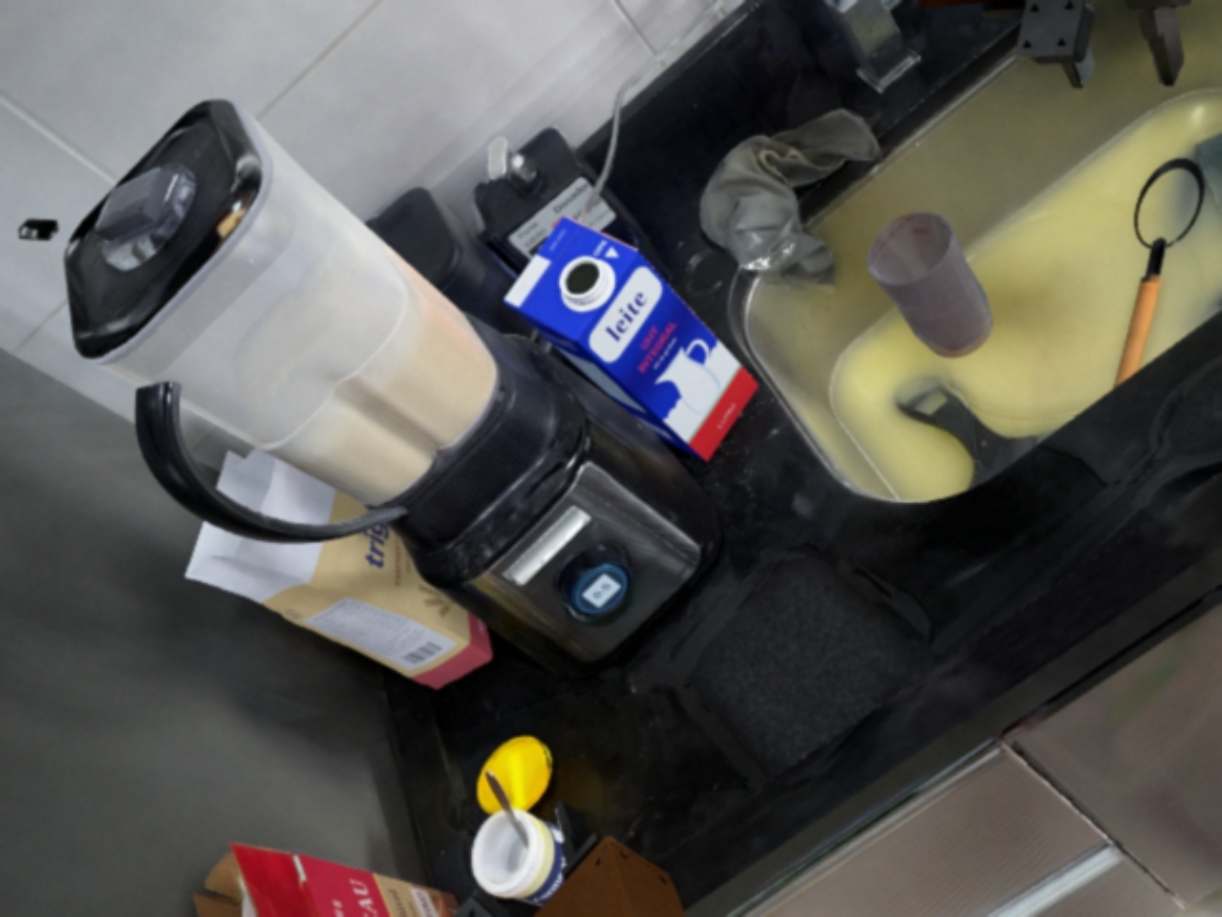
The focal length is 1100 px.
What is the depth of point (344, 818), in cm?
81.2
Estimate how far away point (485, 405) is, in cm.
65.6
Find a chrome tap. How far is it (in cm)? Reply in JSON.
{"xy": [879, 29], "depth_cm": 88.5}
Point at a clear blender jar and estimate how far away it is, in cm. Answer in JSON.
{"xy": [331, 300], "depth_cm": 56.3}
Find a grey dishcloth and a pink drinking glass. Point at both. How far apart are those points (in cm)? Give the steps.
Grey dishcloth: pixel (751, 201), depth ≈ 90.4 cm
Pink drinking glass: pixel (923, 293), depth ≈ 86.7 cm
Difference in the image plane ≈ 15.4 cm
Depth difference = 90.4 - 86.7 = 3.7 cm
Total distance = sqrt(difference in the image plane^2 + depth difference^2) = sqrt(15.4^2 + 3.7^2) = 15.8 cm
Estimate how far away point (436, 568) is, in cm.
70.1
